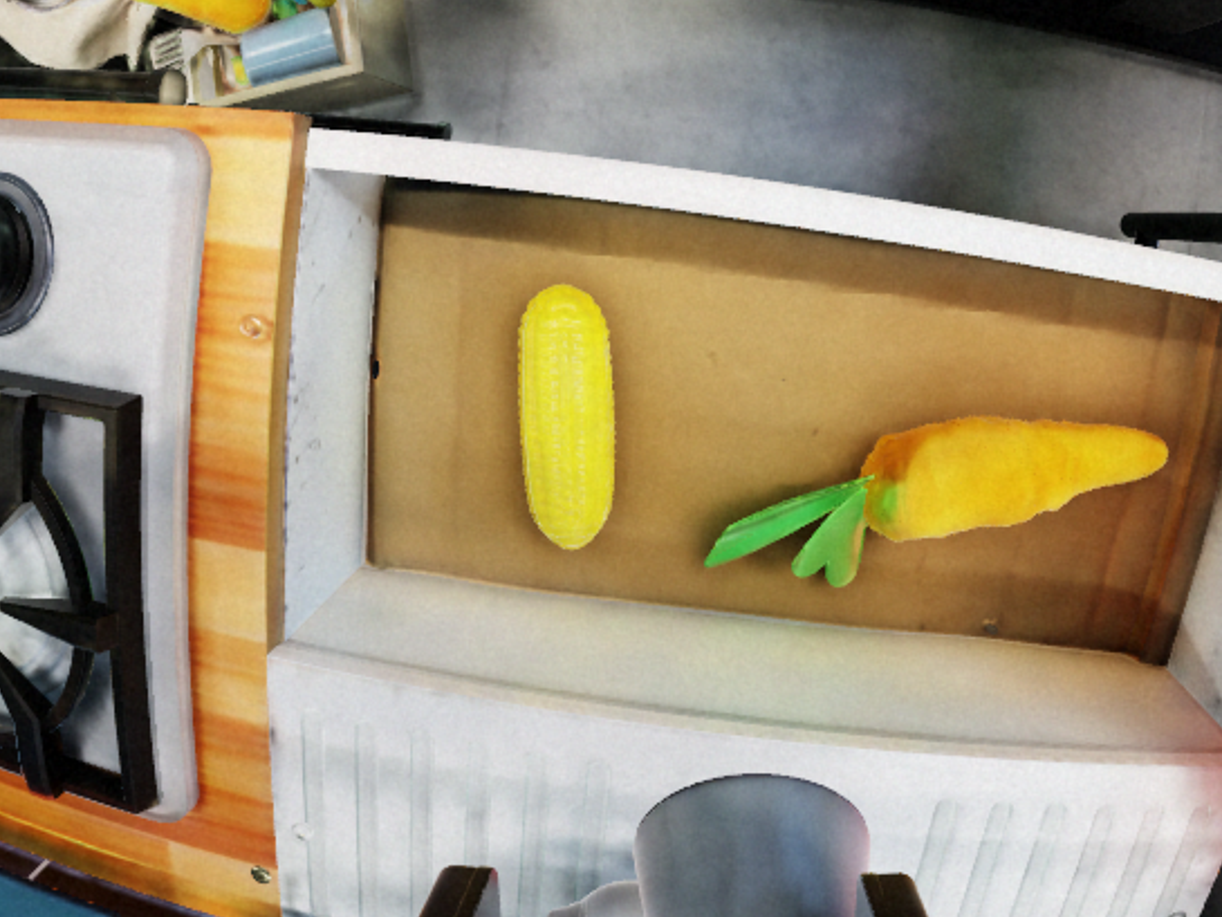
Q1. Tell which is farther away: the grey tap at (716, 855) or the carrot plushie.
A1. The carrot plushie.

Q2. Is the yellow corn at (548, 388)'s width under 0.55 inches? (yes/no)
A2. No.

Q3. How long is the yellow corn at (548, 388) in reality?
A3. 3.6 inches.

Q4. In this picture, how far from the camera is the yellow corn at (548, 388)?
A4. 13.0 inches.

